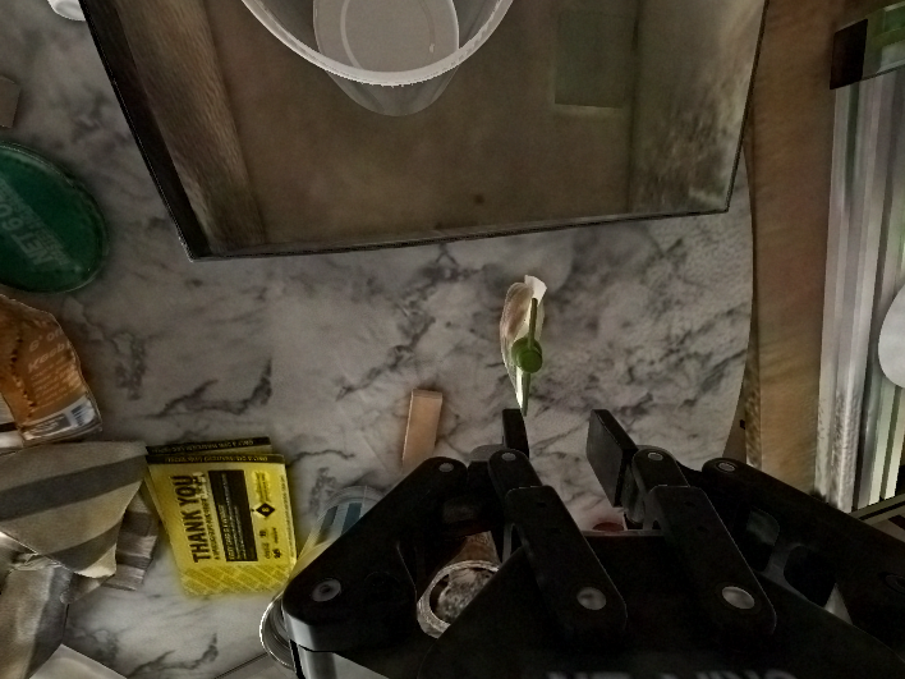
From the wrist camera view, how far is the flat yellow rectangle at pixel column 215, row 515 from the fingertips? Estimated at 34.0 cm.
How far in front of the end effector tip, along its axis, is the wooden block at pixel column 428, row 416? Estimated 16.8 cm.
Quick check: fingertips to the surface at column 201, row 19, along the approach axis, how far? About 15.3 cm.
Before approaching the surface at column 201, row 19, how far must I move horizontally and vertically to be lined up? You'd go 18.1 cm left and 18.4 cm up.
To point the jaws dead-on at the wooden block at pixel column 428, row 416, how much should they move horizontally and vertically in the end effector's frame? Shift 6.9 cm left and 6.8 cm down.
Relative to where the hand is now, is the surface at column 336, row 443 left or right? It's left for the surface at column 336, row 443.
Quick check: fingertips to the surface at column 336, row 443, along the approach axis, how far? Close to 17.4 cm.
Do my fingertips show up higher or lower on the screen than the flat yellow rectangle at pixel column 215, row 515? The fingertips are higher in the picture.
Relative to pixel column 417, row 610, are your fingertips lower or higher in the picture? In the picture, the fingertips appear higher than pixel column 417, row 610.
